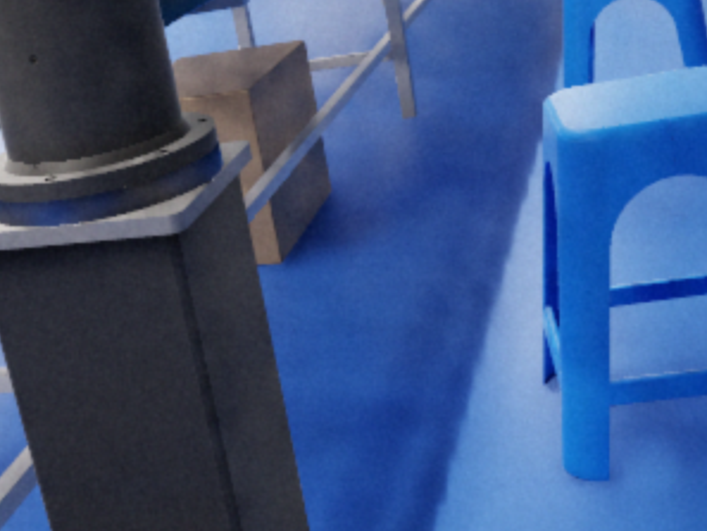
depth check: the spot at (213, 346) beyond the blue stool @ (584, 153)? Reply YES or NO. NO
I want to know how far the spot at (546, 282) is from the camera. 194.0 cm
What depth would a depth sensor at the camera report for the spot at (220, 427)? 69.6 cm
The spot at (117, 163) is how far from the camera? 66.2 cm
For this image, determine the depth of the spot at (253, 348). 76.0 cm
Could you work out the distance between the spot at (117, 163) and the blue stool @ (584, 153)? 103.5 cm
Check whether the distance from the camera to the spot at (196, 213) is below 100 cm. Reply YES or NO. YES
